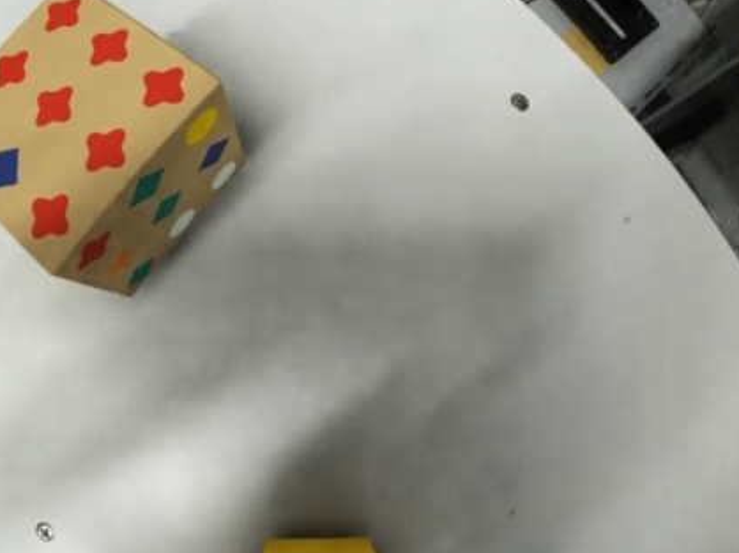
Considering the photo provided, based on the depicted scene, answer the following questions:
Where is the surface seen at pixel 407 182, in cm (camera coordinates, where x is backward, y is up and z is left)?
(-17.3, 3.0, -1.3)

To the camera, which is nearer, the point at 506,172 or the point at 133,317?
the point at 133,317

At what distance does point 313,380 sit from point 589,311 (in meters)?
0.097

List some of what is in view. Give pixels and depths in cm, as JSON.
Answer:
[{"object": "light wood cube", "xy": [110, 133], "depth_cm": 10.5}]

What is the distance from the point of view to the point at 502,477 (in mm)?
165

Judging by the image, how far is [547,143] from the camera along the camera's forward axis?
0.182 m

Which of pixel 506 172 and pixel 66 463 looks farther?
pixel 506 172

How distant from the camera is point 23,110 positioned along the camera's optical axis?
10.3 cm

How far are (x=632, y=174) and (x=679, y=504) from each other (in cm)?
12.8

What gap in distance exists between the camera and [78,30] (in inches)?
4.23

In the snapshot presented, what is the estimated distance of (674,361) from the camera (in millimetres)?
179

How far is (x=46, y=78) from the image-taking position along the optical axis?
0.345ft

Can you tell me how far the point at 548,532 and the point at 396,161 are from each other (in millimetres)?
137

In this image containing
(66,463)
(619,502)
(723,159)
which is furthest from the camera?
(723,159)

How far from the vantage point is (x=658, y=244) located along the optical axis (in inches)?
7.22

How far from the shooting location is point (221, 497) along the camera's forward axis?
153 millimetres

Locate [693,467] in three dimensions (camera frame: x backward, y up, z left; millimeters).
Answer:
(-175, -72, -129)

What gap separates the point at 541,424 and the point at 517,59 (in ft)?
0.428
